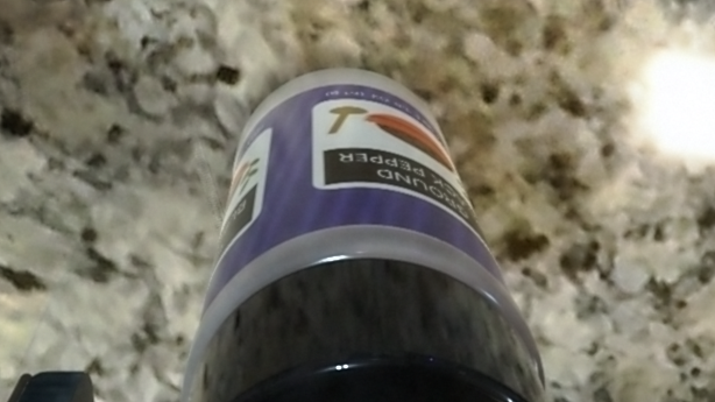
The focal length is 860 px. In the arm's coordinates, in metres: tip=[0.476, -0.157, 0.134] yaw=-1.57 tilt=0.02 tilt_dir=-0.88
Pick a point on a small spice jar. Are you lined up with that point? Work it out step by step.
Small spice jar: at (372, 134)
Spot straight below the gripper: (359, 154)
Gap right in the picture: about -0.001 m
Gap up in the picture: about 0.020 m
Picture right, in the arm's axes = (cos(yaw), sin(yaw)) = (cos(-1.57), sin(-1.57)) = (0.001, -1.000)
Picture up, in the arm's axes = (-sin(yaw), cos(yaw)) = (1.000, 0.001)
Move = gap right * picture right + gap up * picture up = -0.001 * (0.001, -1.000) + 0.020 * (1.000, 0.001) = (0.020, 0.001) m
New position = tip + move = (0.476, -0.157) + (0.020, 0.001) = (0.496, -0.156) m
Length of the move = sqrt(0.020^2 + 0.001^2) = 0.02002 m
Lined up (within 0.02 m)? 0.02002 >= 0.02, so no
